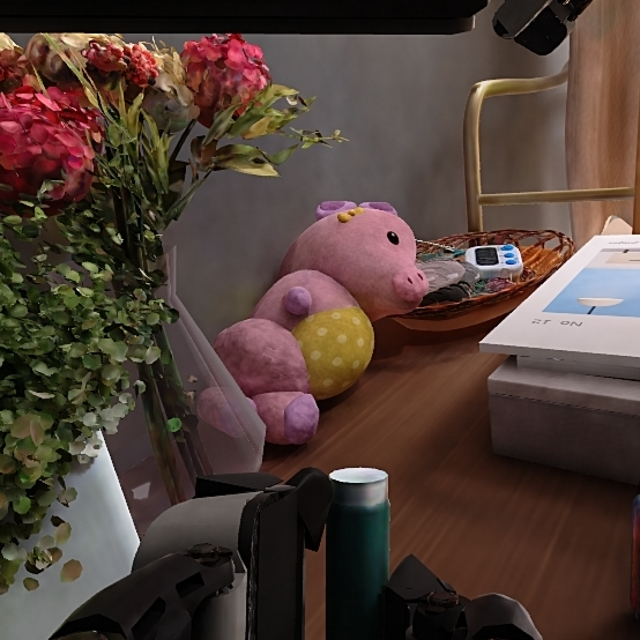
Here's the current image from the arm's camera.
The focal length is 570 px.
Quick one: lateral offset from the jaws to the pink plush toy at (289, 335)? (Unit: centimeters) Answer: Left by 6.2 centimetres
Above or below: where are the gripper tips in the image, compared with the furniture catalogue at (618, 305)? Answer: Below
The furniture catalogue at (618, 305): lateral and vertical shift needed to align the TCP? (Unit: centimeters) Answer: Right by 15.5 centimetres, then up by 10.3 centimetres
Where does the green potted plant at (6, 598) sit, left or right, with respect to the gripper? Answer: Left
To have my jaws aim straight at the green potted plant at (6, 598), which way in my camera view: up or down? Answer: Down
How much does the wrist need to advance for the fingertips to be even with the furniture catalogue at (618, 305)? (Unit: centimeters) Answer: 21.8 centimetres
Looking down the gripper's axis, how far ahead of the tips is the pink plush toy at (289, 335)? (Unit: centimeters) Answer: 23.9 centimetres
